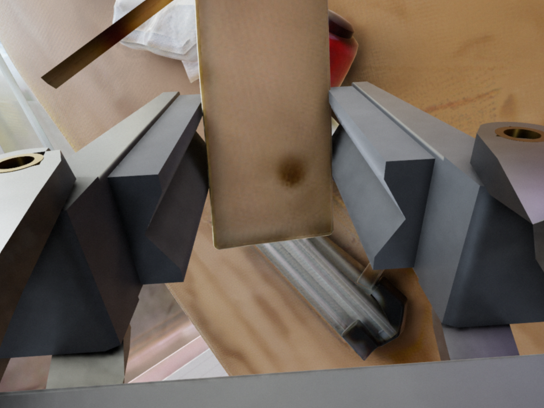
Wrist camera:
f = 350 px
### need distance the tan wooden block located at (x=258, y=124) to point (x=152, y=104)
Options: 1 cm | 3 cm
3 cm

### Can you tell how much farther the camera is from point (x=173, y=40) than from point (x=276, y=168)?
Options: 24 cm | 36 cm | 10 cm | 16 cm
24 cm

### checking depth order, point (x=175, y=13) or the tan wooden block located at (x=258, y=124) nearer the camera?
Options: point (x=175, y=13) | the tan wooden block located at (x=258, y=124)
the tan wooden block located at (x=258, y=124)

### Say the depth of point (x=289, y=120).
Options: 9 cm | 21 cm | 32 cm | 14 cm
9 cm

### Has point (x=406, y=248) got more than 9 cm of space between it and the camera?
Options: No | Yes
No

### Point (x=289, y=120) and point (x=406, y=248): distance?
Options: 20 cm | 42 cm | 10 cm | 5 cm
5 cm

